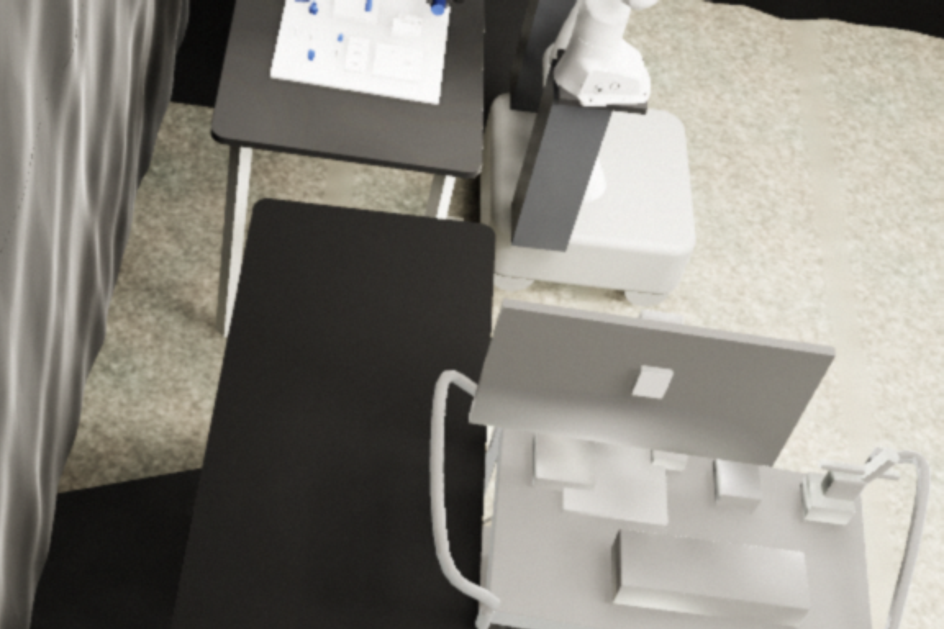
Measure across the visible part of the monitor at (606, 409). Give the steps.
Physical size ~ 57.3 cm
Opposite edges: (478, 383), (784, 447)
Apparent size = sqrt((784 - 478)**2 + (447 - 383)**2) = 313 px
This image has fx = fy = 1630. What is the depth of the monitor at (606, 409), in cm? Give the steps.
Depth = focal length * physical size / apparent size = 1630 * 57.3 / 313 = 298.4 cm
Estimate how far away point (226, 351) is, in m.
3.22
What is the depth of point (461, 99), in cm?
370.3
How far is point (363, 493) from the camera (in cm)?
304.9
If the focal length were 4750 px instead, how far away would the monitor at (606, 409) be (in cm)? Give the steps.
Depth = focal length * physical size / apparent size = 4750 * 57.3 / 313 = 869.6 cm
